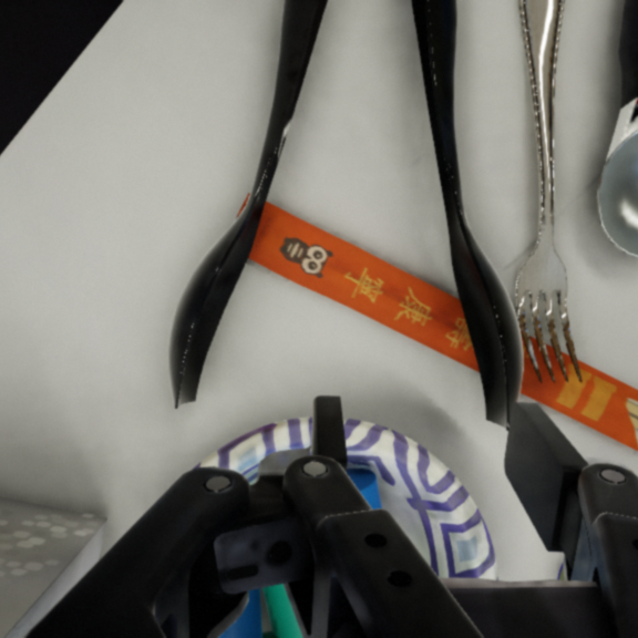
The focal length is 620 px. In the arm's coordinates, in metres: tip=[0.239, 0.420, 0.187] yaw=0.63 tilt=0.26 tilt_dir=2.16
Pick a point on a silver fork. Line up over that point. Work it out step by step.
Silver fork: at (531, 279)
Spot straight below the gripper: (371, 371)
Offset right in the image ≈ 0.074 m
Offset up in the image ≈ 0.047 m
Image right, in the arm's axes = (cos(yaw), sin(yaw)) = (cos(0.63), sin(0.63)) = (0.808, 0.589)
Image up, in the arm's axes = (-sin(yaw), cos(yaw)) = (-0.589, 0.808)
Move = offset right · image right + offset up · image up = 0.074 · (0.808, 0.589) + 0.047 · (-0.589, 0.808) = (0.032, 0.082) m
Goal = tip + move = (0.239, 0.420) + (0.032, 0.082) = (0.271, 0.502) m
Distance to move = √(0.032² + 0.082²) = 0.088 m
Lined up before the move (within 0.02 m)? 0.088 ≥ 0.02, so no
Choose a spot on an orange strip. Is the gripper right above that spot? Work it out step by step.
Orange strip: at (332, 274)
Spot straight below the gripper: (371, 371)
Offset right in the image ≈ -0.020 m
Offset up in the image ≈ 0.046 m
Image right, in the arm's axes = (cos(yaw), sin(yaw)) = (cos(0.63), sin(0.63)) = (0.808, 0.589)
Image up, in the arm's axes = (-sin(yaw), cos(yaw)) = (-0.589, 0.808)
Move = offset right · image right + offset up · image up = -0.020 · (0.808, 0.589) + 0.046 · (-0.589, 0.808) = (-0.043, 0.025) m
Goal = tip + move = (0.239, 0.420) + (-0.043, 0.025) = (0.196, 0.445) m
Distance to move = √((-0.043)² + 0.025²) = 0.050 m
Lined up (within 0.02 m)? 0.050 ≥ 0.02, so no
